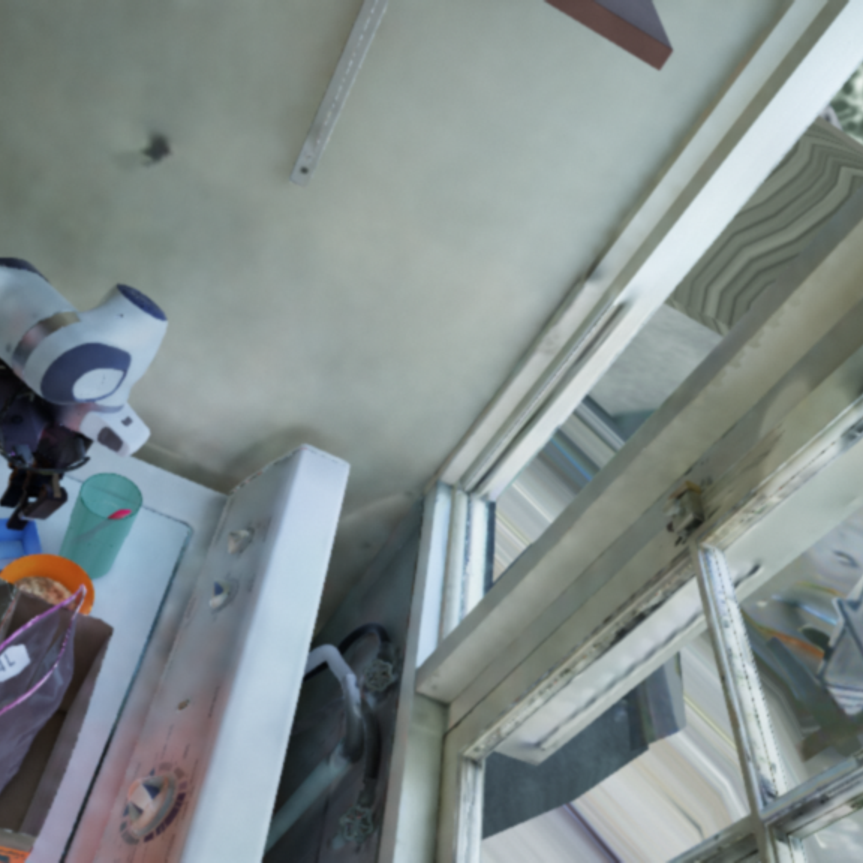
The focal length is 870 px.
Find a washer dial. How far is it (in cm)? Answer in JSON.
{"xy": [159, 793], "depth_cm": 91.8}
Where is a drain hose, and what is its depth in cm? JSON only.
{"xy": [333, 652], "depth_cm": 126.4}
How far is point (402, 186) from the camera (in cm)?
110.5
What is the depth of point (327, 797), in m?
1.229
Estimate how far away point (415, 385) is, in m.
1.309
